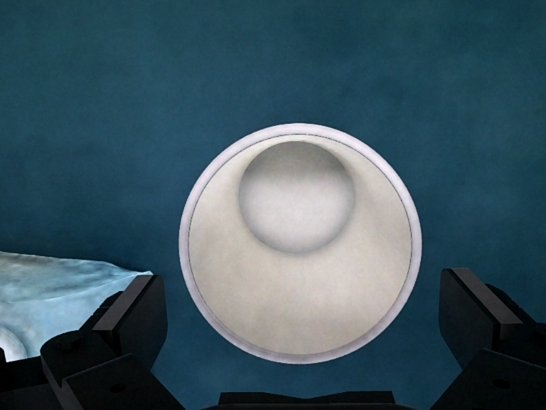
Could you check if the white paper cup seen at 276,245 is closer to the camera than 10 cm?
No
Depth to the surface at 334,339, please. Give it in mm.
About 152 mm from the camera.
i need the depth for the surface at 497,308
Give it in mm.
Its depth is about 111 mm.
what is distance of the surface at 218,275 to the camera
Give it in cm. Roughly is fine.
The surface at 218,275 sits about 16 cm away.
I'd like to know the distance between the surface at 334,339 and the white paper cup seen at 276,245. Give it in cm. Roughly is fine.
Approximately 7 cm.
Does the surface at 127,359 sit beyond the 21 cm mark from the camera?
No
